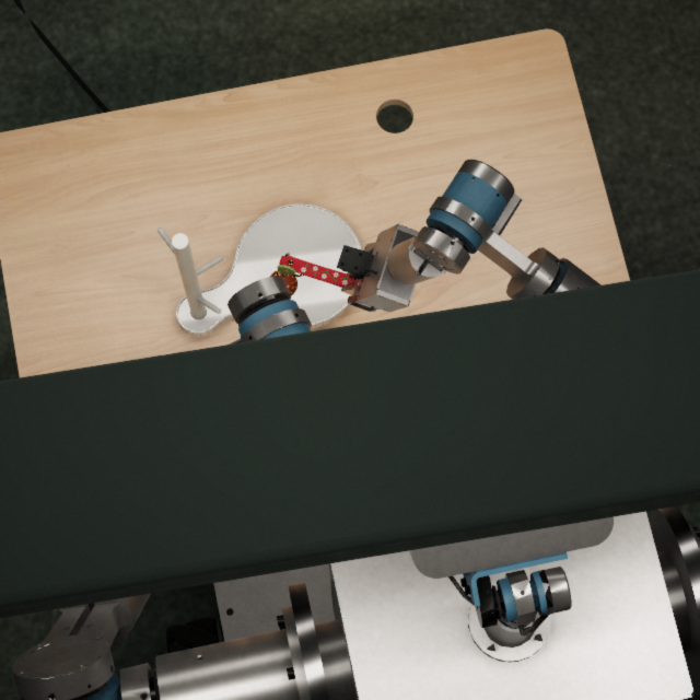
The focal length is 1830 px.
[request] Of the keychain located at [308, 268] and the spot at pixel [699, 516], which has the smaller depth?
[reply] The keychain located at [308, 268].
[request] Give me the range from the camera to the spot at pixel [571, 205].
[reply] Estimated at 2.40m.
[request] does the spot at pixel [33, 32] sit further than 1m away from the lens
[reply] yes
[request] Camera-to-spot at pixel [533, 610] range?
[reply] I'd say 1.39m.
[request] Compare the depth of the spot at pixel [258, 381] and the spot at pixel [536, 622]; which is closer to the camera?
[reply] The closer one is the spot at pixel [258, 381].
